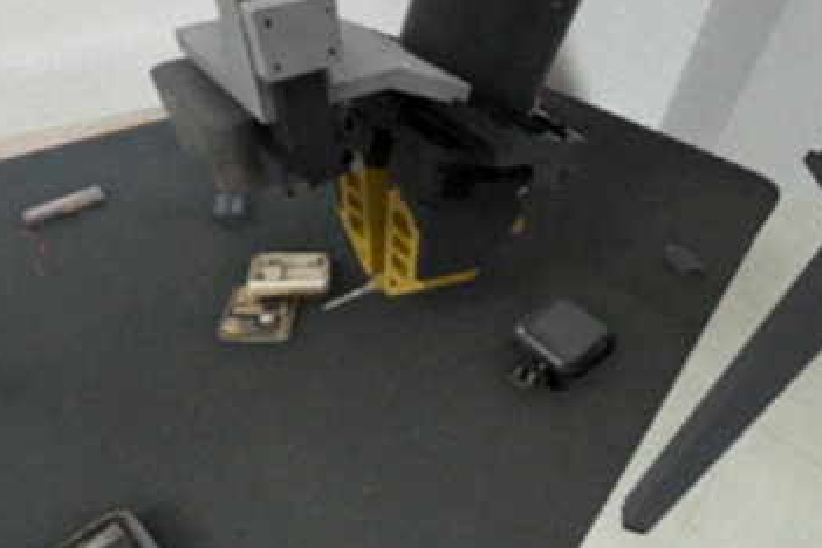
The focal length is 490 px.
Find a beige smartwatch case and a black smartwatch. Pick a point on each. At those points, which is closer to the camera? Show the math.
Beige smartwatch case: at (275, 270), depth ≈ 27.0 cm
Black smartwatch: at (553, 357), depth ≈ 23.2 cm
Depths: 23.2 < 27.0
Closer to the camera: black smartwatch
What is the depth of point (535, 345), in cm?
23.5
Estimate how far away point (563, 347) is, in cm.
23.7
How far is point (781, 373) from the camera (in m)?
0.523
